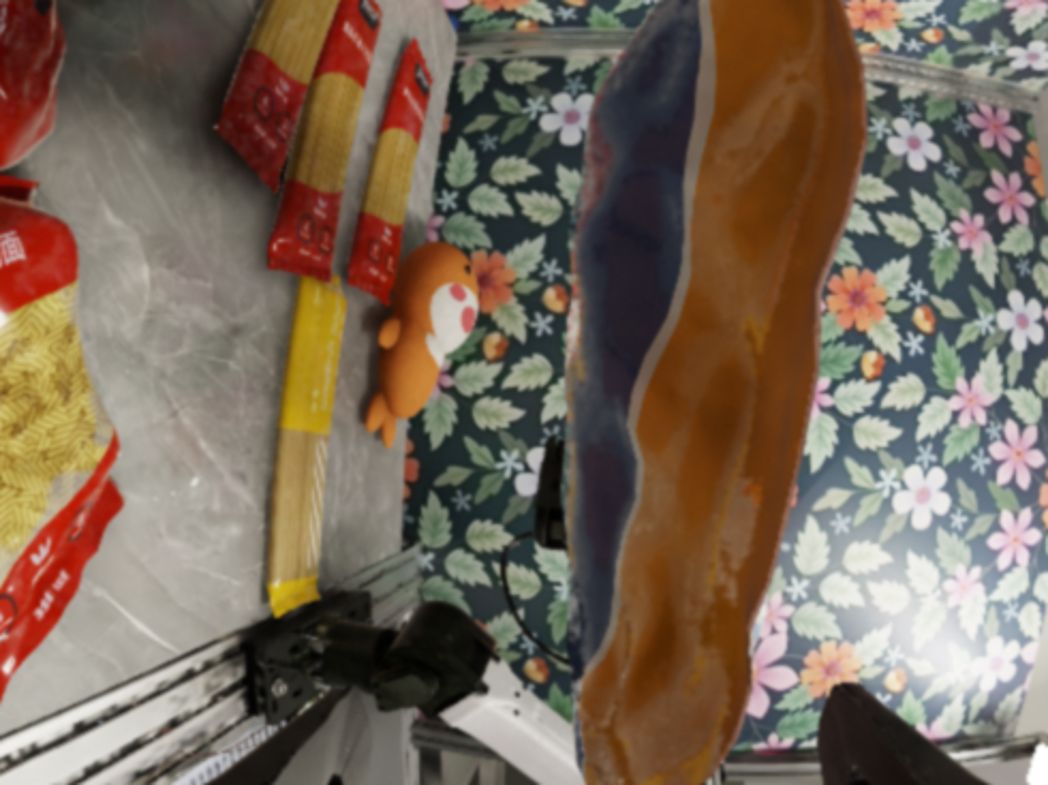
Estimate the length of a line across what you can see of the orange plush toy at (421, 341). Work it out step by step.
Real size ≈ 23.3 cm
Edge pixels: (385, 446), (454, 246)
Size in pixels = √((454 − 385)² + (446 − 246)²) = 212 px
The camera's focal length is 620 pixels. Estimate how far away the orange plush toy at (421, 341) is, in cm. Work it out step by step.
Depth = focal length × real size ÷ size in pixels = 620 × 23.3 ÷ 212 = 68.1 cm
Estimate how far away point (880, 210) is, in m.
0.781
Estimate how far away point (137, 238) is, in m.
0.288
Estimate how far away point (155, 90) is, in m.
0.277
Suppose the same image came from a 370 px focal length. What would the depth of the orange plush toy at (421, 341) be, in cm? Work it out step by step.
Depth = focal length × real size ÷ size in pixels = 370 × 23.3 ÷ 212 = 40.7 cm
